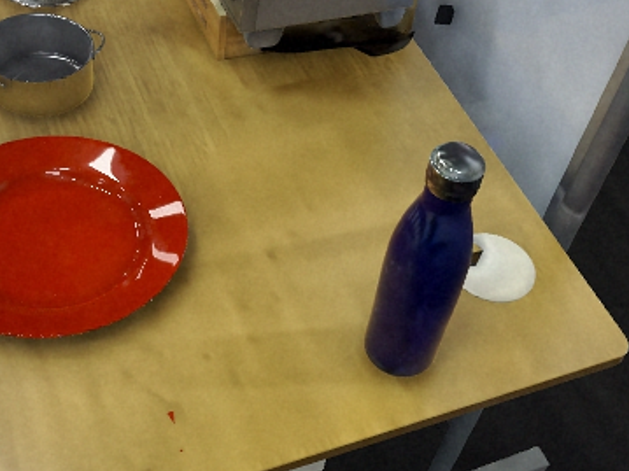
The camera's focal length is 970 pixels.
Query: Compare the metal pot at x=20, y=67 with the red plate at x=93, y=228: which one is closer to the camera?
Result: The red plate
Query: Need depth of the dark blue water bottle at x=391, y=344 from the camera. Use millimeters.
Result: 860 millimetres
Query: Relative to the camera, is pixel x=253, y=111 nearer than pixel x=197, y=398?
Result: No
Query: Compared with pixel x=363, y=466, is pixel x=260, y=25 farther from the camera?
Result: No
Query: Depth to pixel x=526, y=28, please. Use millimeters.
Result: 1129 millimetres
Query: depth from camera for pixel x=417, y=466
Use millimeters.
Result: 1783 millimetres
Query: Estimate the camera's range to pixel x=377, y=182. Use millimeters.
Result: 1070 millimetres
